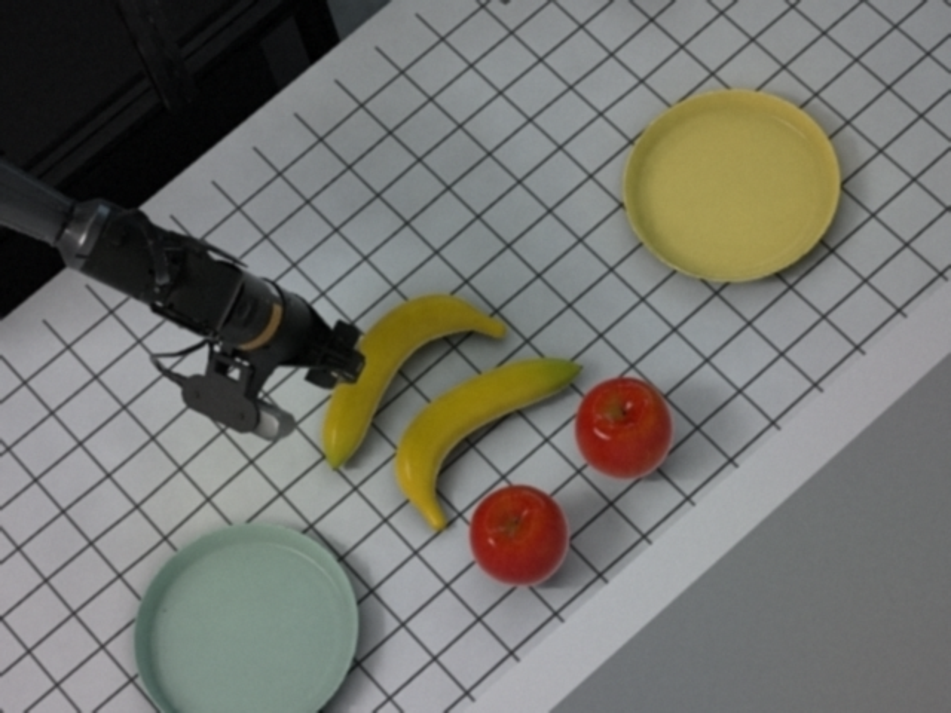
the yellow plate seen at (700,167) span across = 18 cm
